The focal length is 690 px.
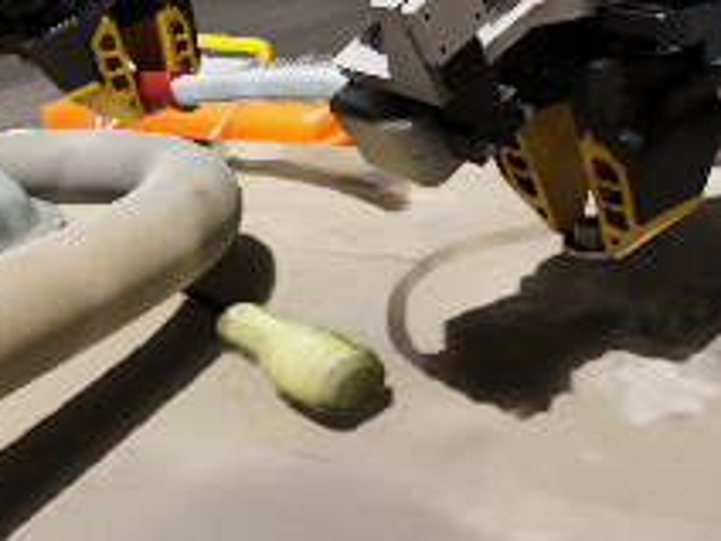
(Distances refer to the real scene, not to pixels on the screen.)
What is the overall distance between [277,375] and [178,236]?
0.071m

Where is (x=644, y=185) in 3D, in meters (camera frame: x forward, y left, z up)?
(0.225, -0.097, 0.030)

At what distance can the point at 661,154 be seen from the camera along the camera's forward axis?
22.4cm

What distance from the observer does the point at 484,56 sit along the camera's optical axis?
190mm

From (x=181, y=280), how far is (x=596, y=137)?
177 millimetres

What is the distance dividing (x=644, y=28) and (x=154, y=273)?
0.200 m

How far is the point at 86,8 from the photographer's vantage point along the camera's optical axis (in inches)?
19.28

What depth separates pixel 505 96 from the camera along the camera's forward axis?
198 mm

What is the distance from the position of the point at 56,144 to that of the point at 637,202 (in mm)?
316

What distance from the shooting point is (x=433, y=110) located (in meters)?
0.204

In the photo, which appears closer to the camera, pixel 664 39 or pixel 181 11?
pixel 664 39

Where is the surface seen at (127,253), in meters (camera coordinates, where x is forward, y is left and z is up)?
(0.290, 0.080, 0.004)

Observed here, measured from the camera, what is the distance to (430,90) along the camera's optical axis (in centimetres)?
19.3

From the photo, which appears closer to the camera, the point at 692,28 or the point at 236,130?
the point at 692,28

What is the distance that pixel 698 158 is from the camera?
0.239 meters

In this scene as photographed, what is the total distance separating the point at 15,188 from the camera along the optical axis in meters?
0.361

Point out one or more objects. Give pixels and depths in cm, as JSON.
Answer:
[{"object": "yellow green screwdriver", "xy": [321, 355], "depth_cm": 27.1}, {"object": "wire brush", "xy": [280, 83], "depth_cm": 44.8}]
